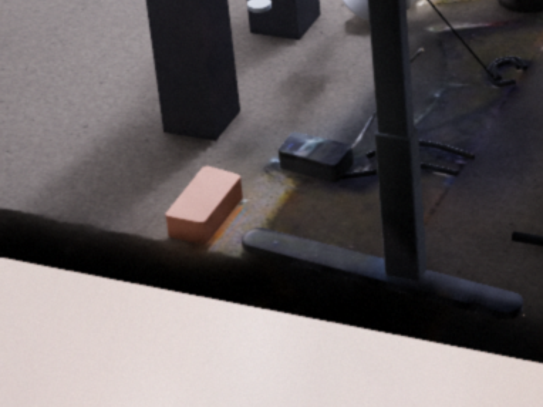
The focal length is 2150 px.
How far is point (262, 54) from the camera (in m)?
5.472
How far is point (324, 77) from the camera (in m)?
5.352
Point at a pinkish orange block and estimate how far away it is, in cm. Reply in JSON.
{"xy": [205, 197], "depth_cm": 481.2}
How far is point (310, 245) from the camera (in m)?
4.671
